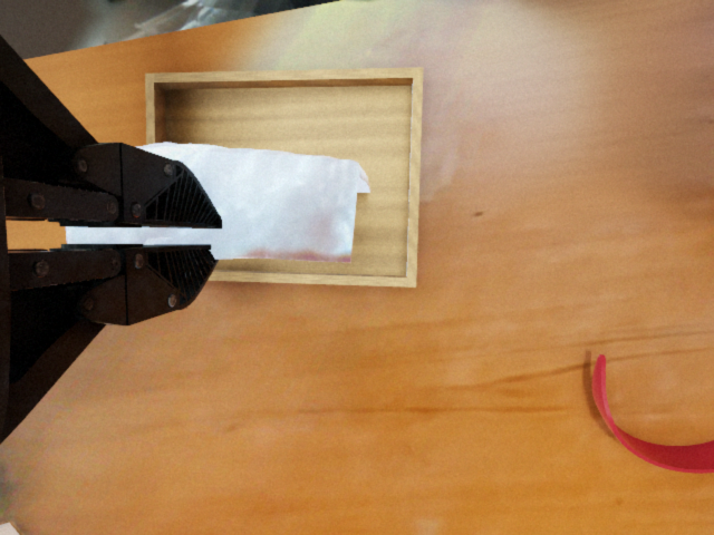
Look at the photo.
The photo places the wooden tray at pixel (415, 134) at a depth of 0.332 m.
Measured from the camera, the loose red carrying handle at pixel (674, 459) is 0.338 m away.
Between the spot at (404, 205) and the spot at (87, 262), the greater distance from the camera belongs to the spot at (404, 205).
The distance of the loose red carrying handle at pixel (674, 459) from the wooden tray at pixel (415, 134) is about 0.348 m.
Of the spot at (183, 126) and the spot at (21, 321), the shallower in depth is the spot at (21, 321).
